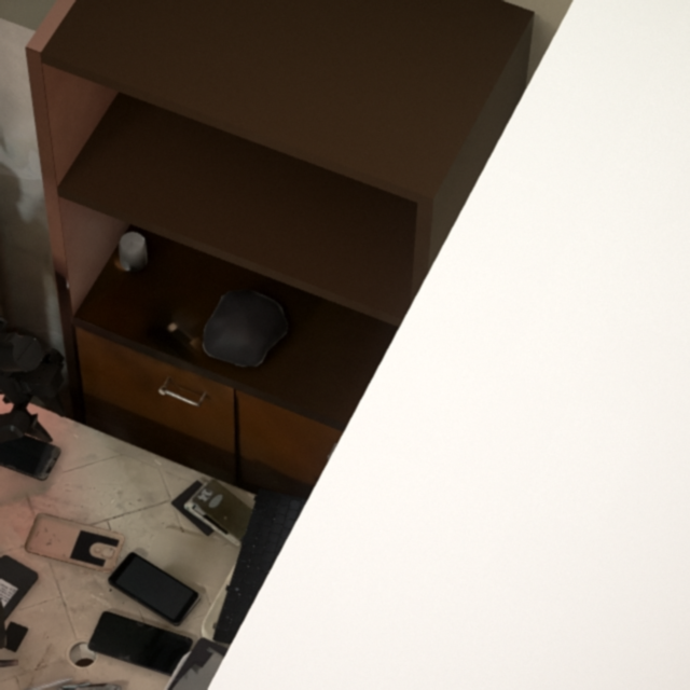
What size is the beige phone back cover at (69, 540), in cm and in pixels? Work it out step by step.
Real size ≈ 16.2 cm
Edges: (30, 530), (119, 554)
Size in the image = sqrt((119 - 30)^2 + (554 - 530)^2) = 92 px
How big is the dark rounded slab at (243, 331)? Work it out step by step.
Real size ≈ 13.0 cm
Edges: (229, 362), (262, 295)
Size in the image = sqrt((262 - 229)^2 + (362 - 295)^2) = 75 px
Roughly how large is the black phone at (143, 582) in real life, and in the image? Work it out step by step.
Real size ≈ 15.2 cm
Edges: (118, 566), (190, 612)
Size in the image = sqrt((190 - 118)^2 + (612 - 566)^2) = 85 px
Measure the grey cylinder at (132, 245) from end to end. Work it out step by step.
Real size ≈ 7.0 cm
Edges: (131, 232), (134, 271)
Size in the image = sqrt((134 - 131)^2 + (271 - 232)^2) = 39 px
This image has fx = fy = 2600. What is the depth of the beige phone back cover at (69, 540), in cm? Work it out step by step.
Distance from the camera = focal length * real size / size in the image = 2600 * 16.2 / 92 = 457.8 cm
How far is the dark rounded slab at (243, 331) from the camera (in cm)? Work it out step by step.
Distance from the camera = focal length * real size / size in the image = 2600 * 13.0 / 75 = 450.7 cm
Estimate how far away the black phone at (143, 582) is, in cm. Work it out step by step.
Distance from the camera = focal length * real size / size in the image = 2600 * 15.2 / 85 = 464.9 cm
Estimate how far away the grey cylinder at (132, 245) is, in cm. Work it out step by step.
Distance from the camera = focal length * real size / size in the image = 2600 * 7.0 / 39 = 466.7 cm
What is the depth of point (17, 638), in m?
4.353
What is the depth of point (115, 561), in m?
4.435
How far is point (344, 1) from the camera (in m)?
3.962
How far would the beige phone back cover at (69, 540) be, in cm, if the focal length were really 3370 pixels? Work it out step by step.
Distance from the camera = focal length * real size / size in the image = 3370 * 16.2 / 92 = 593.4 cm
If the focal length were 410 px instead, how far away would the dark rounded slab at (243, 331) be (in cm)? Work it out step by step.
Distance from the camera = focal length * real size / size in the image = 410 * 13.0 / 75 = 71.1 cm
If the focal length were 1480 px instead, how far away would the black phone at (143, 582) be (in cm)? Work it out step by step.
Distance from the camera = focal length * real size / size in the image = 1480 * 15.2 / 85 = 264.7 cm
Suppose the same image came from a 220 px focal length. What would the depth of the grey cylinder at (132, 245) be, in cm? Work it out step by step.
Distance from the camera = focal length * real size / size in the image = 220 * 7.0 / 39 = 39.5 cm
